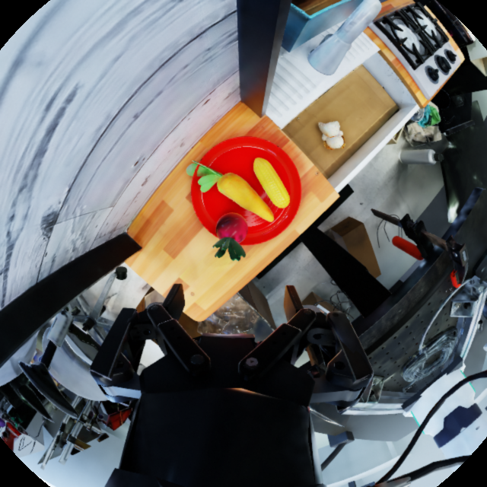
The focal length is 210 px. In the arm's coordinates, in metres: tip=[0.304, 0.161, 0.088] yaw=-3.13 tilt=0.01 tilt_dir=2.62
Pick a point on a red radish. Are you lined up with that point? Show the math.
Red radish: at (230, 233)
Spot straight below the gripper: (237, 248)
Offset right in the picture ≈ -0.011 m
Offset up in the picture ≈ 0.008 m
Picture right, in the arm's axes = (cos(yaw), sin(yaw)) = (cos(-3.13), sin(-3.13)) = (-1.000, -0.012)
Picture up, in the arm's axes = (-sin(yaw), cos(yaw)) = (0.012, -1.000)
Move = offset right * picture right + offset up * picture up = -0.011 * (-1.000, -0.012) + 0.008 * (0.012, -1.000) = (0.011, -0.008) m
New position = tip + move = (0.304, 0.161) + (0.011, -0.008) = (0.315, 0.153) m
Distance to move = sqrt(0.011^2 + (-0.008)^2) = 0.014 m
Lined up (within 0.02 m)? 0.014 < 0.02, so yes
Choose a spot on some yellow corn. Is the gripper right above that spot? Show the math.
Yellow corn: at (281, 198)
Spot straight below the gripper: (237, 248)
Offset right in the picture ≈ 0.070 m
Offset up in the picture ≈ 0.059 m
Picture right, in the arm's axes = (cos(yaw), sin(yaw)) = (cos(-3.13), sin(-3.13)) = (-1.000, -0.012)
Picture up, in the arm's axes = (-sin(yaw), cos(yaw)) = (0.012, -1.000)
Move = offset right * picture right + offset up * picture up = 0.070 * (-1.000, -0.012) + 0.059 * (0.012, -1.000) = (-0.069, -0.060) m
New position = tip + move = (0.304, 0.161) + (-0.069, -0.060) = (0.235, 0.101) m
Distance to move = sqrt((-0.069)^2 + (-0.060)^2) = 0.091 m
Lined up (within 0.02 m)? 0.091 >= 0.02, so no
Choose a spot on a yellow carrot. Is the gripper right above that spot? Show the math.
Yellow carrot: at (237, 189)
Spot straight below the gripper: (237, 248)
Offset right in the picture ≈ 0.001 m
Offset up in the picture ≈ 0.072 m
Picture right, in the arm's axes = (cos(yaw), sin(yaw)) = (cos(-3.13), sin(-3.13)) = (-1.000, -0.012)
Picture up, in the arm's axes = (-sin(yaw), cos(yaw)) = (0.012, -1.000)
Move = offset right * picture right + offset up * picture up = 0.001 * (-1.000, -0.012) + 0.072 * (0.012, -1.000) = (0.000, -0.072) m
New position = tip + move = (0.304, 0.161) + (0.000, -0.072) = (0.304, 0.089) m
Distance to move = sqrt(0.000^2 + (-0.072)^2) = 0.072 m
Lined up (within 0.02 m)? 0.072 >= 0.02, so no
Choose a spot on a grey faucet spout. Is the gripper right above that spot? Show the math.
Grey faucet spout: at (329, 61)
Spot straight below the gripper: (237, 248)
Offset right in the picture ≈ 0.104 m
Offset up in the picture ≈ 0.236 m
Picture right, in the arm's axes = (cos(yaw), sin(yaw)) = (cos(-3.13), sin(-3.13)) = (-1.000, -0.012)
Picture up, in the arm's axes = (-sin(yaw), cos(yaw)) = (0.012, -1.000)
Move = offset right * picture right + offset up * picture up = 0.104 * (-1.000, -0.012) + 0.236 * (0.012, -1.000) = (-0.101, -0.237) m
New position = tip + move = (0.304, 0.161) + (-0.101, -0.237) = (0.203, -0.076) m
Distance to move = sqrt((-0.101)^2 + (-0.237)^2) = 0.258 m
Lined up (within 0.02 m)? 0.258 >= 0.02, so no
